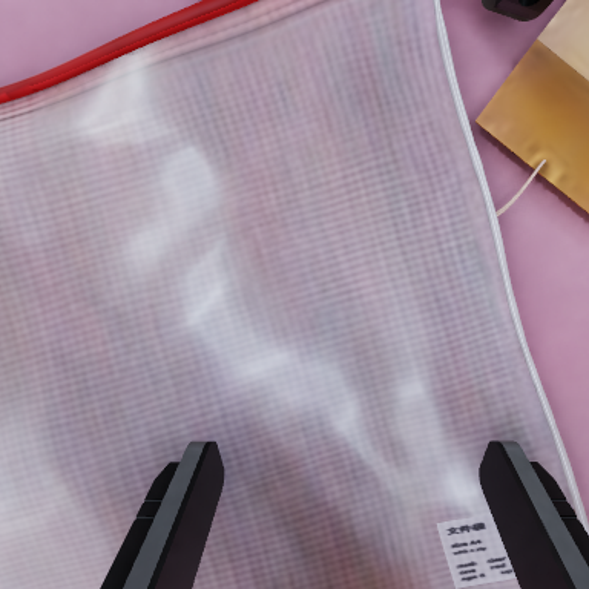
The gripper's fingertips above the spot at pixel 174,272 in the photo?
No.

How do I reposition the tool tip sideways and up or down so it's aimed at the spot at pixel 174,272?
6.6 centimetres to the left and 4.5 centimetres up.

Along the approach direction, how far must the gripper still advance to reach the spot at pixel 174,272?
About 3.8 centimetres, forward only.

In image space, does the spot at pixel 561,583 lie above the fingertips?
No.

